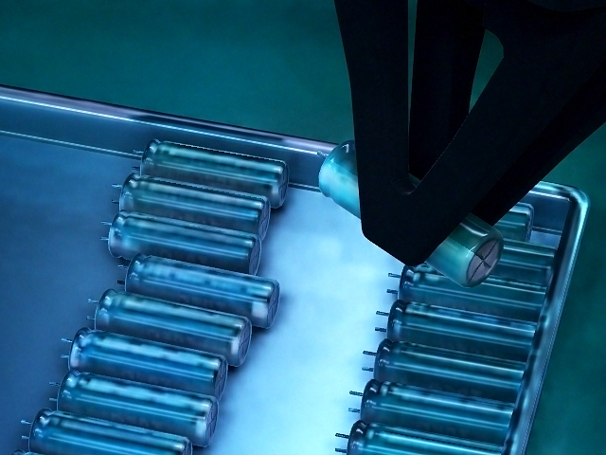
<question>i need the depth for the capacitor near (484, 250)
Give it in millimetres.</question>
<answer>502 millimetres.</answer>
<question>Taking depth into account, what's the distance between the surface at (216, 154) and the capacitor near (484, 250) in millimetres?</question>
<answer>213 millimetres.</answer>
<question>If I'm looking through this camera, how far away is the surface at (368, 350) in millimetres?</question>
<answer>674 millimetres.</answer>
